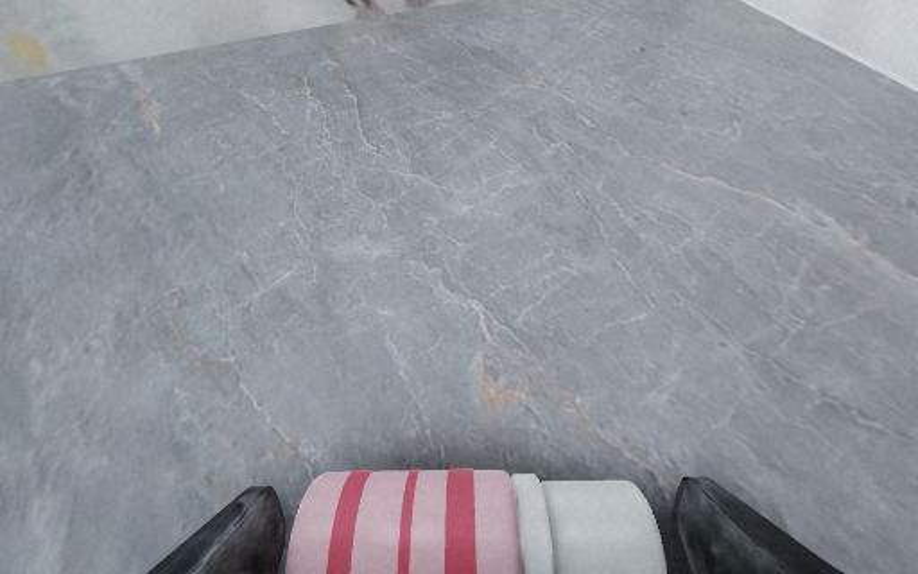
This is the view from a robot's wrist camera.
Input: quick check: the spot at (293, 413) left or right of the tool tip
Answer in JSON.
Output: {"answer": "left"}
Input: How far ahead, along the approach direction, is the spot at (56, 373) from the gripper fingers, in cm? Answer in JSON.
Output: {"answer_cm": 4.6}
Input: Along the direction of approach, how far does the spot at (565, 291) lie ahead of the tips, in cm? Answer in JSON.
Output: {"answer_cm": 7.1}
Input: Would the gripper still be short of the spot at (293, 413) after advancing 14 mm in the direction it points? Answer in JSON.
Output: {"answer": true}
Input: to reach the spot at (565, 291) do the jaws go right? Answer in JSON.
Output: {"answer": true}
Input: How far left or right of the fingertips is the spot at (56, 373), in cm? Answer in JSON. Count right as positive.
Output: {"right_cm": -13.6}
